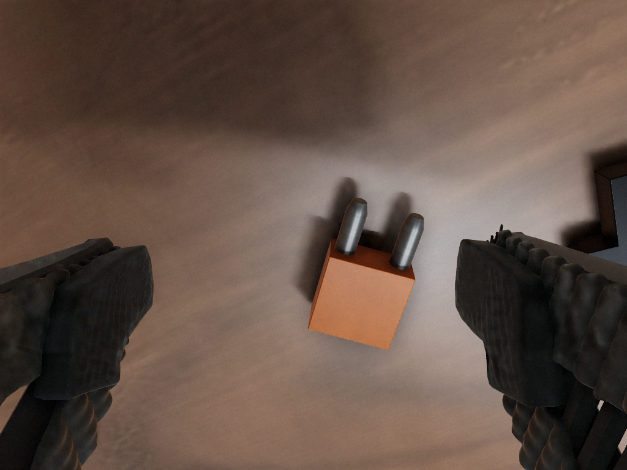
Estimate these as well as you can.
Q1. quick q: the point at x=423, y=321 farther from cam than the point at x=527, y=131? Return a boolean.
A1. true

Q2. Need depth of the orange connector @ x=341, y=300 from the camera. Roughly is fine. Use a full sentence.
A2. The picture puts the orange connector @ x=341, y=300 at a depth of 5 in.

Q3. How far do you reckon the orange connector @ x=341, y=300 is from the point at x=604, y=324? Roughly is fine. Use a full sentence.
A3. The segment joining the orange connector @ x=341, y=300 and the point at x=604, y=324 has a length of 3 in.

Q4. In this picture, how far from the camera is the point at x=111, y=28? Roughly is fine. Use a full sentence.
A4. The depth of the point at x=111, y=28 is 4 in.

Q5. Who's farther from the camera here, the point at x=604, y=324 or the point at x=477, y=228? Use a full sentence.
A5. Of the point at x=604, y=324 and the point at x=477, y=228, the one with the larger depth is the point at x=477, y=228.

